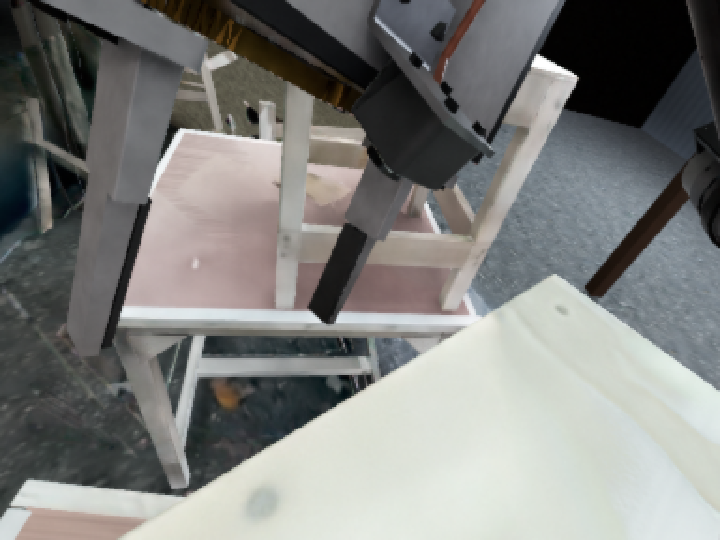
how much farther is the spot at (186, 210) compared to the white wooden stool near (458, 252)
A) 8.1 cm B) 15.8 cm
Answer: B
how much farther is the spot at (520, 137) compared to the spot at (584, 347)
A) 35.4 cm B) 77.0 cm
Answer: A
how much farther is the spot at (435, 259) compared to the spot at (377, 0)
A) 47.3 cm B) 15.4 cm C) 82.7 cm D) 27.0 cm
Answer: A
How much distance separates the camera from the spot at (297, 237)?
A) 49.8 cm B) 24.1 cm
Answer: A
Tell me the distance from the camera to the spot at (510, 456).
A) 7.1 cm B) 10.2 cm
Answer: A
